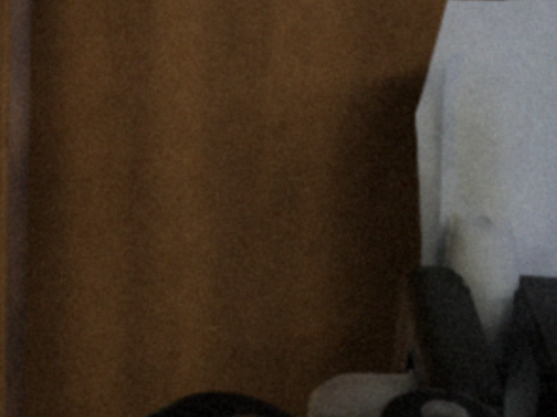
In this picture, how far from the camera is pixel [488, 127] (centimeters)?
Around 16.8 cm.
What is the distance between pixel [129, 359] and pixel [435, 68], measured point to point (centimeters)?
Looks like 7.4 cm.
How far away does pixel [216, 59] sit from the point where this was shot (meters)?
The camera is 0.195 m from pixel [216, 59].
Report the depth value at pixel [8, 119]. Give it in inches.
About 7.1 in.
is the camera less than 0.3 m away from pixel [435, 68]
yes
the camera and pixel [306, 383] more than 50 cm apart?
no
